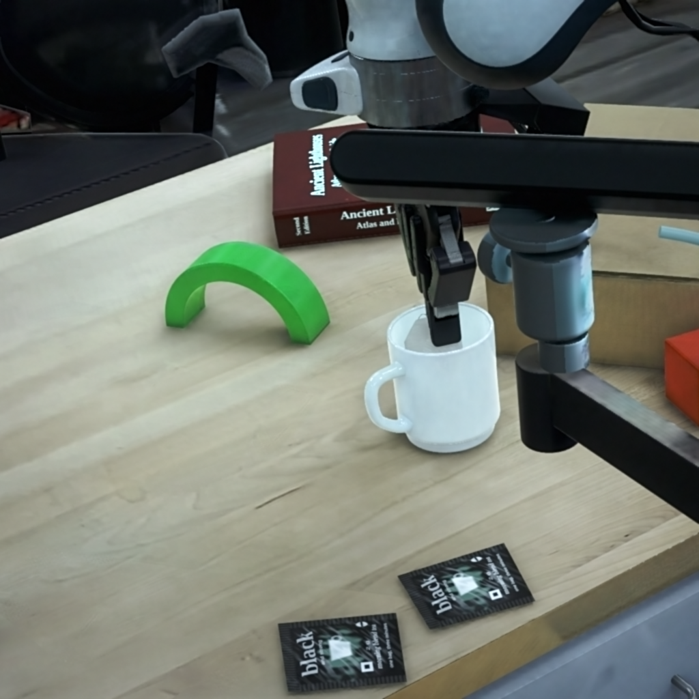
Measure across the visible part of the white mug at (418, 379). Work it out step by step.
Actual span ~ 9.9 cm
Opposite edges: (366, 383), (496, 374)
Span in pixels = sqrt((496 - 366)**2 + (383 - 374)**2) = 130 px
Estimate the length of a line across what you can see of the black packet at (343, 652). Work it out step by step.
Actual span ~ 7.5 cm
Opposite edges: (283, 658), (401, 647)
Span in pixels = sqrt((401 - 283)**2 + (658 - 647)**2) = 119 px
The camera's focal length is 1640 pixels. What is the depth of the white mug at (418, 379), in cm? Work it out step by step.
Depth = focal length * actual span / span in pixels = 1640 * 9.9 / 130 = 124.9 cm
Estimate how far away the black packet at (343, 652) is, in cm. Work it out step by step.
Depth = focal length * actual span / span in pixels = 1640 * 7.5 / 119 = 103.4 cm
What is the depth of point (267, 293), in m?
1.38
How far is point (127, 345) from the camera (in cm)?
142.7
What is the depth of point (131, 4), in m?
2.88
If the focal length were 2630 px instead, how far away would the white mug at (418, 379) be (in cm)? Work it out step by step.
Depth = focal length * actual span / span in pixels = 2630 * 9.9 / 130 = 200.3 cm
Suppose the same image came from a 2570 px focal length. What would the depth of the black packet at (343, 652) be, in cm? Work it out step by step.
Depth = focal length * actual span / span in pixels = 2570 * 7.5 / 119 = 162.0 cm
